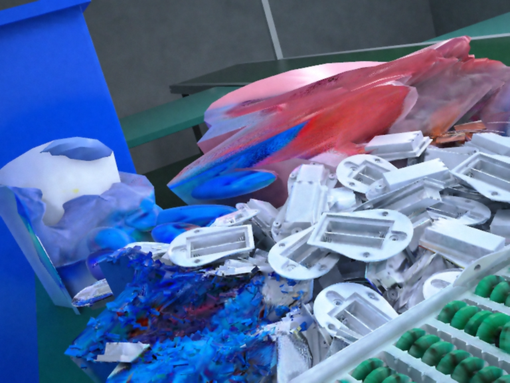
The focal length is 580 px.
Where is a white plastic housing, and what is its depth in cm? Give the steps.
Position in the image: (330, 233)
Opposite edges: (308, 239), (412, 233)
Apparent span = √((412 - 308)² + (239 - 233)²) = 104 px
True span ≈ 8.3 cm
Distance = focal length × true span / apparent span = 580 × 8.3 / 104 = 46.3 cm
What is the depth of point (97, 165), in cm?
78.4
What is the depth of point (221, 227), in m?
0.559
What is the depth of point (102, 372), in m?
0.501
